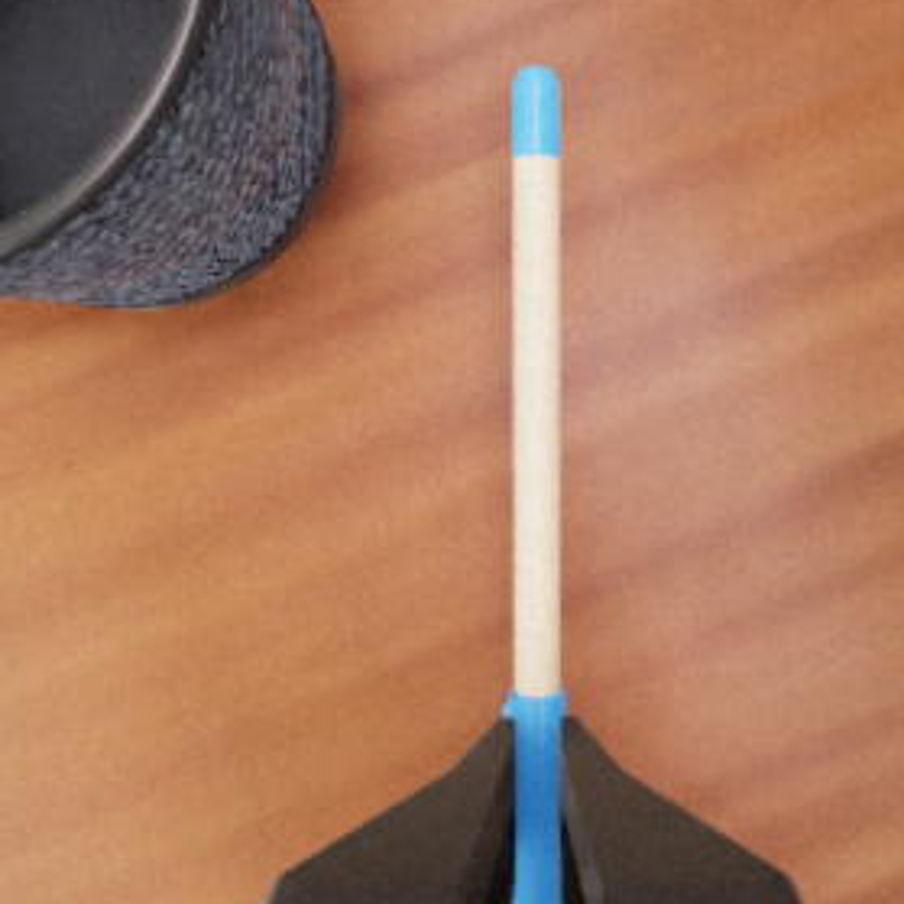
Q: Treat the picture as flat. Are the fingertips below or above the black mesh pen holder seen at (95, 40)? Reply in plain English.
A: In the picture, the fingertips are below the black mesh pen holder seen at (95, 40).
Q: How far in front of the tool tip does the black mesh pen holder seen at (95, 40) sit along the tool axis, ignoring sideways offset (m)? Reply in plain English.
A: Looks like 0.071 m.
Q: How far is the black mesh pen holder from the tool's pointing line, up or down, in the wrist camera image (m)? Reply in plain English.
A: The black mesh pen holder is 0.117 m up.
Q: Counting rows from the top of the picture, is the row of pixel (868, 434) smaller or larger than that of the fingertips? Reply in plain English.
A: The row number is smaller for pixel (868, 434).
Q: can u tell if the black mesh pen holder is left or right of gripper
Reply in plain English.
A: The black mesh pen holder? left.
